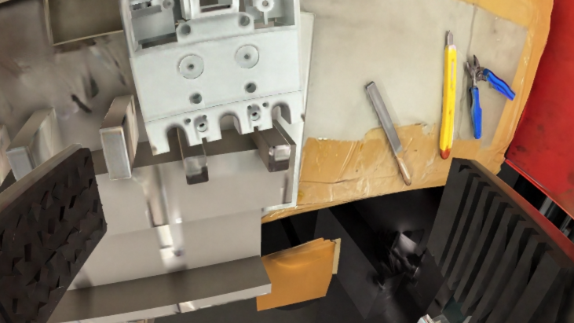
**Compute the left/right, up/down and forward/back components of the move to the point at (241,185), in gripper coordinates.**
left by 2 cm, down by 6 cm, forward by 13 cm

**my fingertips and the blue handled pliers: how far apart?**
37 cm

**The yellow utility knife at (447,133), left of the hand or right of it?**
right

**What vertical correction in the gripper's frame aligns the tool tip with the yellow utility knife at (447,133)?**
down by 6 cm

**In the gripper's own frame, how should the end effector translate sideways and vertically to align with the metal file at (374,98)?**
right by 8 cm, down by 2 cm

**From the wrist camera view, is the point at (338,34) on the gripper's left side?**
no

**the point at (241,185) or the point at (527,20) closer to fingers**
the point at (241,185)

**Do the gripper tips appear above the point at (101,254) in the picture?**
yes

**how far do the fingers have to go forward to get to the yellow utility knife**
27 cm

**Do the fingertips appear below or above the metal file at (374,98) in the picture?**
below

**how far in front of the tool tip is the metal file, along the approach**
23 cm

